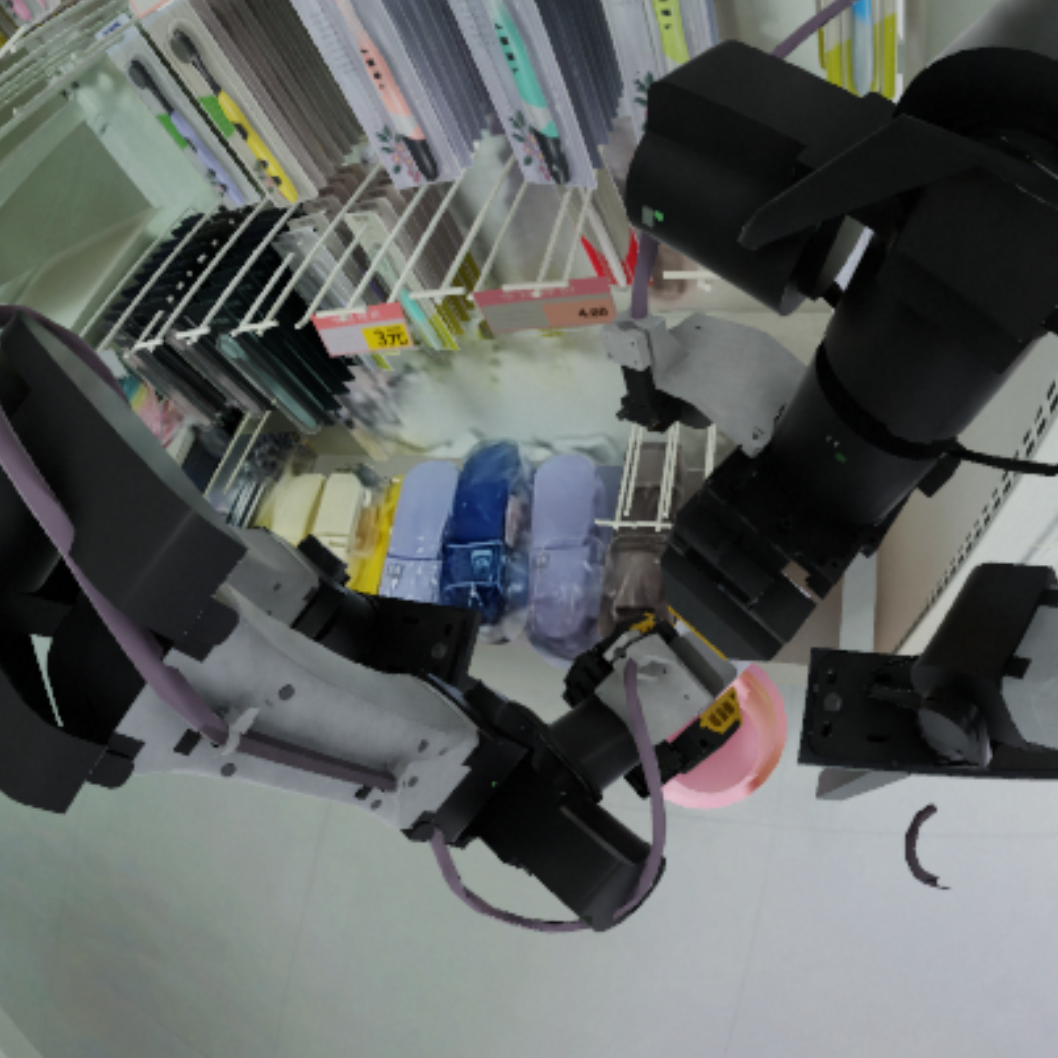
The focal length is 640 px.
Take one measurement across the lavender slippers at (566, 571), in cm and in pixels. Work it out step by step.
Physical size ≈ 34.1 cm
Edges: (562, 668), (573, 455)
Size in the image = √((573 − 562)² + (668 − 455)²) = 213 px
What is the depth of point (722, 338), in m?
0.256
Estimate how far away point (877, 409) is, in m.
0.166
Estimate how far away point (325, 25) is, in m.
0.296
